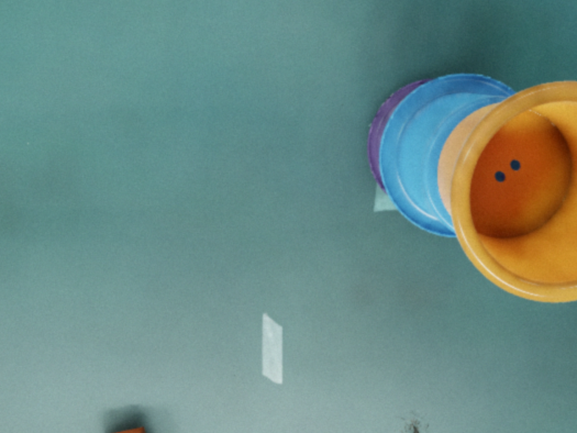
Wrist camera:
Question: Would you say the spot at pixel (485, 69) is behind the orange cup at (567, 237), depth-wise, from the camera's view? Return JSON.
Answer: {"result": true}

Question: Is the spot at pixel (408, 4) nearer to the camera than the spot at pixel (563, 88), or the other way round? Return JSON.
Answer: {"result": "spot at pixel (563, 88)"}

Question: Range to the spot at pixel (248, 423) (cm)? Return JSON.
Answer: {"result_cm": 41.8}

